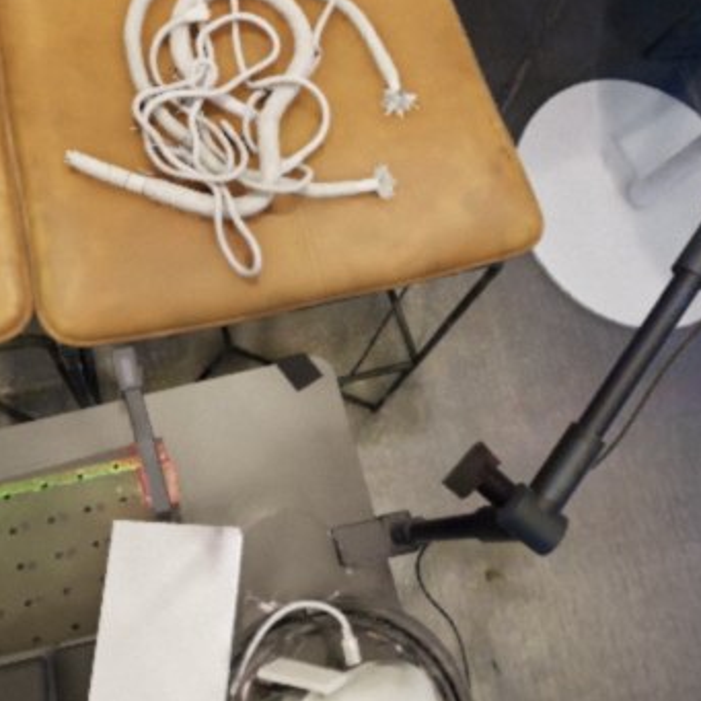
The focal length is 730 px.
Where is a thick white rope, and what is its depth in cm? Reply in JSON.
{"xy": [109, 173], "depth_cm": 59.8}
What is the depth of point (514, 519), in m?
0.367
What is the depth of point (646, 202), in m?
1.573
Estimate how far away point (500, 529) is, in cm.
39.1
